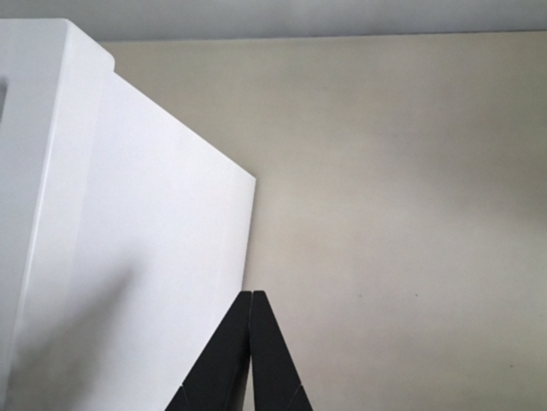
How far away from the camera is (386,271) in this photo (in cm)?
27.9

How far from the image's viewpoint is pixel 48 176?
0.077 meters

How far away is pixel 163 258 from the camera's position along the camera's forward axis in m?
0.141

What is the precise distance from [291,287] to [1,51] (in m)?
0.273

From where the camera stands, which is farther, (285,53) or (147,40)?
(147,40)

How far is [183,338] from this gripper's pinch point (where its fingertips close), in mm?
111

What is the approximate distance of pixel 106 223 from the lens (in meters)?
0.101

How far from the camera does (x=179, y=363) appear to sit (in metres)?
0.174

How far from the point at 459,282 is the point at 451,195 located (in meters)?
0.087

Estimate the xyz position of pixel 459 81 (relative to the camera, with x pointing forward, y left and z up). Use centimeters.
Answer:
(28.1, -19.7, 13.1)

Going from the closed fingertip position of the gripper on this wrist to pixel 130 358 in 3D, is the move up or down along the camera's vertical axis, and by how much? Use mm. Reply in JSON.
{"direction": "down", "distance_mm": 38}

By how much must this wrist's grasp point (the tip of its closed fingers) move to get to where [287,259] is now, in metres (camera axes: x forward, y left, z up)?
(0.204, -0.023, -0.027)

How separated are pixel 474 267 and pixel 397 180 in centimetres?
11.3

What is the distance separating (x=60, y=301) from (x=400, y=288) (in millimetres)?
281

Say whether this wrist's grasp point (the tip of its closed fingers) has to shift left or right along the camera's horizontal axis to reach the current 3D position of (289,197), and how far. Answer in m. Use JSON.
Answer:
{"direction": "right", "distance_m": 0.025}

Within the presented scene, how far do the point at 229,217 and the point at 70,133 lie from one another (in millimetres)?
158

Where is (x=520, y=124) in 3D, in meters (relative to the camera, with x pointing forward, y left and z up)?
(0.269, -0.250, 0.082)

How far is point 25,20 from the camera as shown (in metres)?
0.082

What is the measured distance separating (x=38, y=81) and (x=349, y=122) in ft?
0.897

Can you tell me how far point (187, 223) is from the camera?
6.38 inches

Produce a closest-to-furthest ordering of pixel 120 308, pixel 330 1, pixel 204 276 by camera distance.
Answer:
pixel 120 308
pixel 204 276
pixel 330 1

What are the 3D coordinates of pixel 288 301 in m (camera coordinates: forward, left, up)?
(0.294, -0.017, -0.106)

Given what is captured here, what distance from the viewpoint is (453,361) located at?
26.2 cm

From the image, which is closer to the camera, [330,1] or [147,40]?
[330,1]

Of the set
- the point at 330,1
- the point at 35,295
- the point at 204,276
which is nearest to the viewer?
the point at 35,295

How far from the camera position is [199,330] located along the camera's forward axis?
7.86 inches

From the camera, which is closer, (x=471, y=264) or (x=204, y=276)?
(x=204, y=276)
